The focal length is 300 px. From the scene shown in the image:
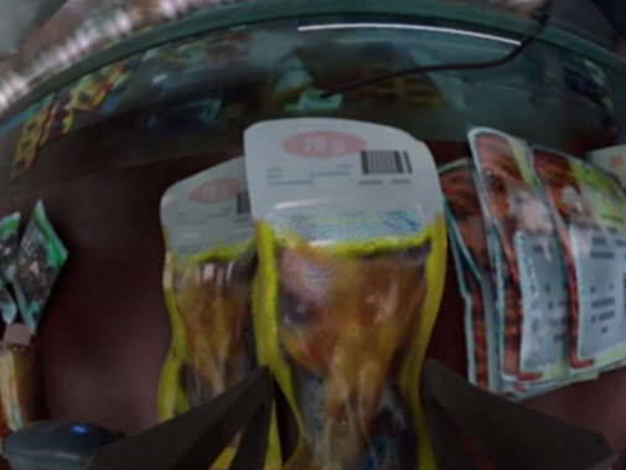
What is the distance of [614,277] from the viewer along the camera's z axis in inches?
4.40

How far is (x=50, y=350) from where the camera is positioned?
16.7cm

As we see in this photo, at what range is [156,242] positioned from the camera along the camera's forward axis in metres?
0.17

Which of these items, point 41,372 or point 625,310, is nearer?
point 625,310

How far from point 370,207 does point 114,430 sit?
21.8cm

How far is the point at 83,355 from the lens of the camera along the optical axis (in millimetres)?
162

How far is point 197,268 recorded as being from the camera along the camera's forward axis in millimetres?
146

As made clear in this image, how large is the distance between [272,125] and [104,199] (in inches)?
6.27

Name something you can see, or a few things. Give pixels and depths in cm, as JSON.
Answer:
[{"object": "yellow snack packet", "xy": [383, 270], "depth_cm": 10.1}]

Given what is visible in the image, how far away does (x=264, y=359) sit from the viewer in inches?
5.33

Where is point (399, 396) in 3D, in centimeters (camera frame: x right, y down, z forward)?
(3.1, 5.9, 9.6)

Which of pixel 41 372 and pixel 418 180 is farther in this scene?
pixel 41 372

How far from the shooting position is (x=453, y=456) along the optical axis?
72mm

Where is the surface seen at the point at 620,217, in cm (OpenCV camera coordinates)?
(19.5, -1.7, 12.1)

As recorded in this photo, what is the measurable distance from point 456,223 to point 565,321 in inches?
3.29

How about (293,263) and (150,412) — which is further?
(150,412)

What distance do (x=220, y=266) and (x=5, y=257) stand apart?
0.24 m

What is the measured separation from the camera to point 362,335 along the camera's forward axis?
0.10 metres
